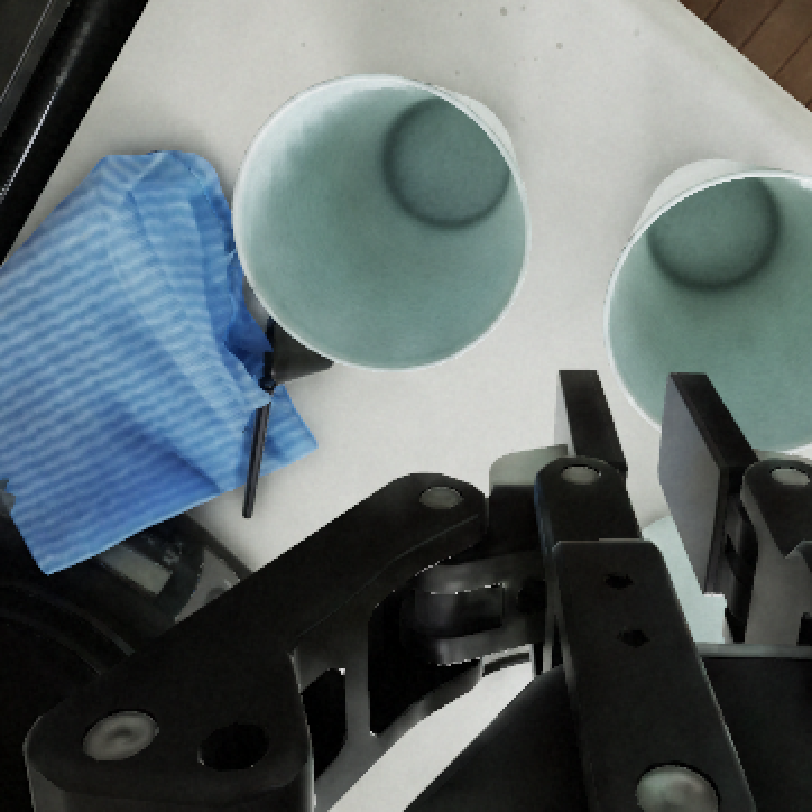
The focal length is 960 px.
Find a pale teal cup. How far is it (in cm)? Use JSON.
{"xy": [326, 241], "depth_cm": 33.9}
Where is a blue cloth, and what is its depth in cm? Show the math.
Position in the image: (146, 348)
Edges: (47, 215), (185, 511)
Apparent size = sqrt((185 - 47)**2 + (511 - 215)**2) = 327 px
Real size ~ 14.6 cm
Depth = focal length * real size / apparent size = 960 * 14.6 / 327 = 42.9 cm
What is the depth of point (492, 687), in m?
0.50
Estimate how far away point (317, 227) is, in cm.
33.6
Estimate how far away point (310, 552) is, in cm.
10.7
